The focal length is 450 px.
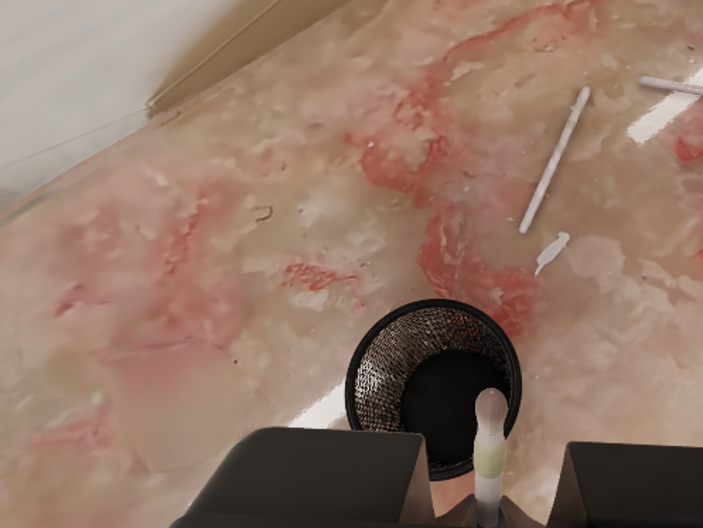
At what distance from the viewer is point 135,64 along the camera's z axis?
1.507 ft

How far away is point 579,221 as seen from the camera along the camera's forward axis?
317mm

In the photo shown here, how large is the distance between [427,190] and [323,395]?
17.9 cm

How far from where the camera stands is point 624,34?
371 mm

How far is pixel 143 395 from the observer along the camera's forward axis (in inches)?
15.28

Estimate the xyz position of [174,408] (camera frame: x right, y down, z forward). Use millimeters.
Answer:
(-112, 105, 375)

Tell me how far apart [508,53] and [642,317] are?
277 mm

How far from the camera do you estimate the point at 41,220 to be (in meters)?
0.500

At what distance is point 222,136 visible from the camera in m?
0.475

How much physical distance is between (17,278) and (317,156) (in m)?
0.268

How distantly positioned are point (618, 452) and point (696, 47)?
467mm

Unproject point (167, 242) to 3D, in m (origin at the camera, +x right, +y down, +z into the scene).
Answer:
(-0.136, -0.016, 0.442)

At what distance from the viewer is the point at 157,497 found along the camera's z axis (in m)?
0.351

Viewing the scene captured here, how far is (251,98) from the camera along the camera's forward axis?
19.11 inches
